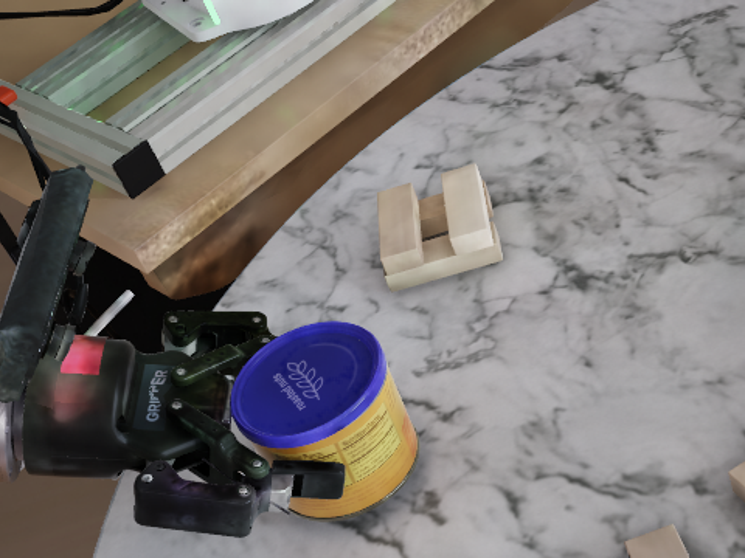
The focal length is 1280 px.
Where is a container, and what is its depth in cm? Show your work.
Position in the image: (343, 375)
Endpoints: (234, 421), (381, 347)
Size in the image = sqrt((381 - 234)^2 + (421 - 347)^2) = 165 px
True size ≈ 8.6 cm
Depth = focal length * true size / size in the image = 1280 * 8.6 / 165 = 66.7 cm
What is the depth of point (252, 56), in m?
1.14
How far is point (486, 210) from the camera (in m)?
0.83
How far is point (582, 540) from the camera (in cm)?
63.0
